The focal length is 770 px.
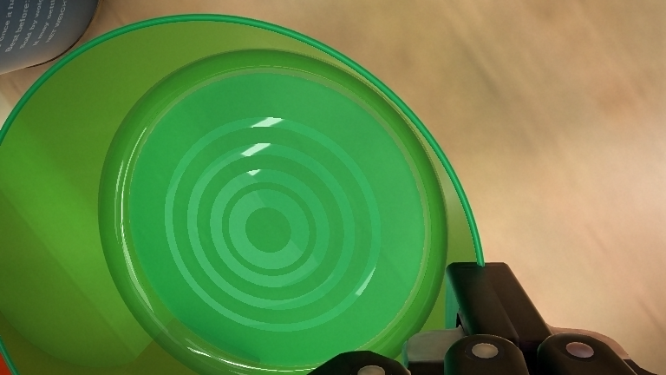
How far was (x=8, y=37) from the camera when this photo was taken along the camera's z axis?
0.207m

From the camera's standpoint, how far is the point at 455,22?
0.220 metres

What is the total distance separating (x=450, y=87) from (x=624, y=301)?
84 mm

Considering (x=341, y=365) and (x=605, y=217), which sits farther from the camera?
(x=605, y=217)

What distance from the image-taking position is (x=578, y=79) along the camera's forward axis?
8.55 inches

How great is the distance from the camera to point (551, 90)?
0.721 ft

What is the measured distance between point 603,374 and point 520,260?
0.128 m

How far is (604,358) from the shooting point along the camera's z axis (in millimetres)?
116

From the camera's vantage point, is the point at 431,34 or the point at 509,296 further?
the point at 431,34

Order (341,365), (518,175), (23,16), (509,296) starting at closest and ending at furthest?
(341,365), (509,296), (23,16), (518,175)

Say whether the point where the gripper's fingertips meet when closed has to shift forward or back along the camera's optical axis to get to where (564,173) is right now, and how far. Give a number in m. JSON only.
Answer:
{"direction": "forward", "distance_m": 0.062}

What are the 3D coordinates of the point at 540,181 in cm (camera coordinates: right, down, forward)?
(6.2, -0.2, 22.9)

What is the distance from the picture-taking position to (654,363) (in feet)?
0.780

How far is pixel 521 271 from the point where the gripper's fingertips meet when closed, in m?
0.080

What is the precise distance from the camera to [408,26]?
8.82 inches

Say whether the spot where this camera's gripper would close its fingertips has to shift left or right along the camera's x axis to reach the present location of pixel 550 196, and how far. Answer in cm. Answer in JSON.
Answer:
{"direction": "right", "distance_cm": 3.5}

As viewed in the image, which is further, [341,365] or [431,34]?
[431,34]

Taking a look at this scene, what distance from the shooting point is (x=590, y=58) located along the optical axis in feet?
0.704

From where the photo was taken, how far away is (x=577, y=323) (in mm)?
240

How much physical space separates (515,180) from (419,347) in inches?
4.39

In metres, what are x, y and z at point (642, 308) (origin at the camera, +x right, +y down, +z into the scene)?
(0.093, 0.037, 0.233)

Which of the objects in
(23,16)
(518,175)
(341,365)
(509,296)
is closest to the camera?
(341,365)

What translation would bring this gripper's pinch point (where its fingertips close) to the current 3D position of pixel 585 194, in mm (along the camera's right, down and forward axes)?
(44, -22, 62)

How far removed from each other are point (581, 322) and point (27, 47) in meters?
0.185

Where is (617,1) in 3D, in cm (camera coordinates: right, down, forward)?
(7.7, -5.0, 20.8)
